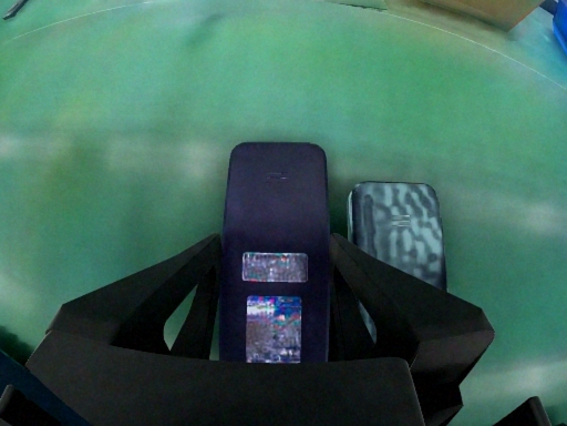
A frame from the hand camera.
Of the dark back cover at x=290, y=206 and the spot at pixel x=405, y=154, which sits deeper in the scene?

The spot at pixel x=405, y=154, by depth.

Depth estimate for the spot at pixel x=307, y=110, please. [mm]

Roughly 159 mm from the viewpoint.

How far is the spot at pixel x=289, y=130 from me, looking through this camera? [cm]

Maybe 15.5 cm.

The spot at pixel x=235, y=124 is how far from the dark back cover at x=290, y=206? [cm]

Just about 6.4 cm.

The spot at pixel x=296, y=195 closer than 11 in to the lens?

Yes.

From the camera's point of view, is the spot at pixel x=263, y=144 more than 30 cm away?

No.

